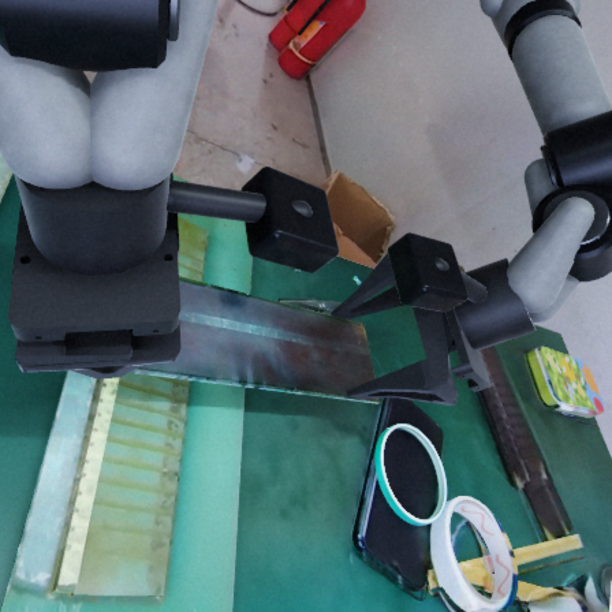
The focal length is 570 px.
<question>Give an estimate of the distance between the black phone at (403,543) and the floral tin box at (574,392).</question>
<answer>415 millimetres</answer>
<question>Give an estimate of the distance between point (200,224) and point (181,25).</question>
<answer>307 millimetres</answer>
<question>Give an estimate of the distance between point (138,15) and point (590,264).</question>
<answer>333 millimetres</answer>
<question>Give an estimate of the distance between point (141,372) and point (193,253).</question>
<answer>152 millimetres</answer>
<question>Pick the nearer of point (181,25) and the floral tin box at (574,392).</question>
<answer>Point (181,25)</answer>
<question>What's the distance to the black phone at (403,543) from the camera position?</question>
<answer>467 millimetres</answer>
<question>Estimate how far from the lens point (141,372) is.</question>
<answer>331 millimetres</answer>
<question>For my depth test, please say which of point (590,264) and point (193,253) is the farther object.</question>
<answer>Point (193,253)</answer>
